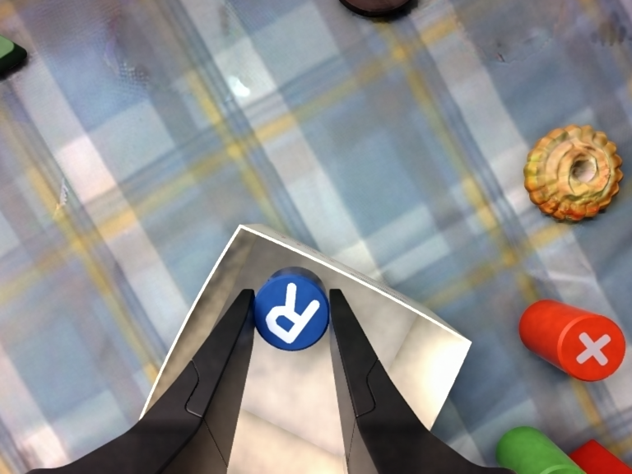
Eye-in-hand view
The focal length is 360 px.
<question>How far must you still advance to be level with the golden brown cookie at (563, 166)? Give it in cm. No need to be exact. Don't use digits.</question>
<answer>six centimetres</answer>
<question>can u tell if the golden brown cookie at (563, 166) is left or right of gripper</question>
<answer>right</answer>
